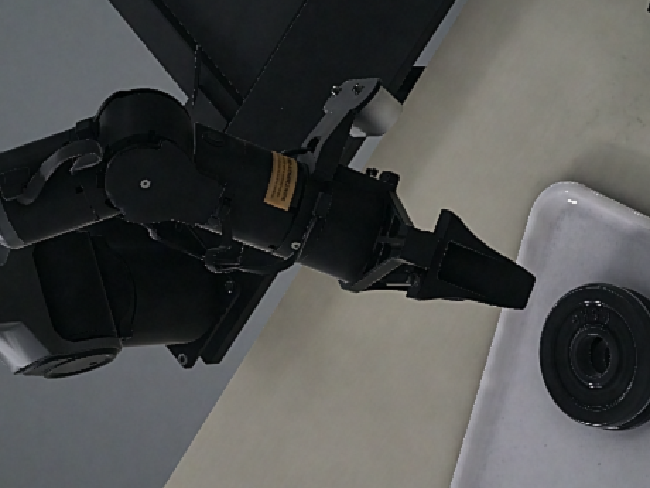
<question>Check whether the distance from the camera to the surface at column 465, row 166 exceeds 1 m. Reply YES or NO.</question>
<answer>YES</answer>
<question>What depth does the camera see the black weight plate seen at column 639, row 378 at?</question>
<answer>1.98 m</answer>
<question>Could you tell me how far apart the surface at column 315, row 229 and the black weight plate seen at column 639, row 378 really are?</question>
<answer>0.27 m</answer>
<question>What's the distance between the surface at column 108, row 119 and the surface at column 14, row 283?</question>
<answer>0.28 m</answer>
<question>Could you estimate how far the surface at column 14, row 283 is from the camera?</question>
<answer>2.08 m</answer>
